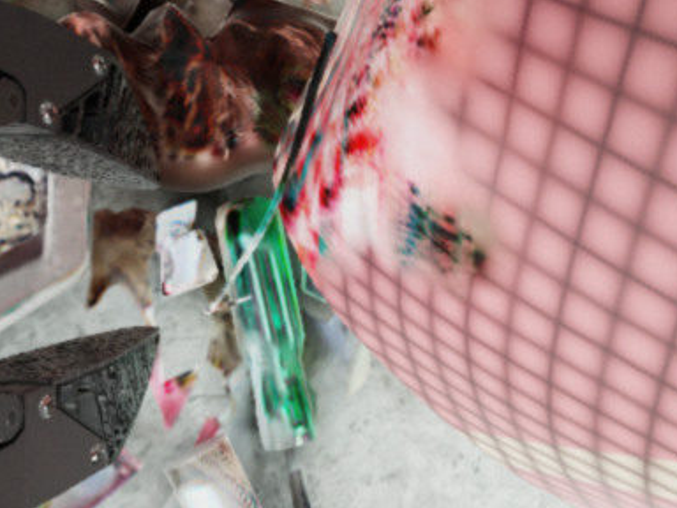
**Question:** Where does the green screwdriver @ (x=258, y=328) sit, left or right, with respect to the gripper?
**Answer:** Right.

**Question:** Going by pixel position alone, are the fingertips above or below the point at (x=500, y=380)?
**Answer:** The fingertips appear above the point at (x=500, y=380) in the image.

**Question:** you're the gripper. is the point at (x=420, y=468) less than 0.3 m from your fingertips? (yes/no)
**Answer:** yes

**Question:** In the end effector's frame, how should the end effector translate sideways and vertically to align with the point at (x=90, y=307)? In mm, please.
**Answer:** The gripper should go 39 mm left and 20 mm down.

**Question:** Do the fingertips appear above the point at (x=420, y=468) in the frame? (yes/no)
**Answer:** Yes.

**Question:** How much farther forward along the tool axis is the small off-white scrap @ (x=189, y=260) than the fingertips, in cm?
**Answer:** Approximately 3.3 cm.

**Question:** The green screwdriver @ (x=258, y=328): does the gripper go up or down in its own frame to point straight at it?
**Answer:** It's down.

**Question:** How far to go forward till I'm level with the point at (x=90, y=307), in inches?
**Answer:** Roughly 1.3 in ahead of the tips.

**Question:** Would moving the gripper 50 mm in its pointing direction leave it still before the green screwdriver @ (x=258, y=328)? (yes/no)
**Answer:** no

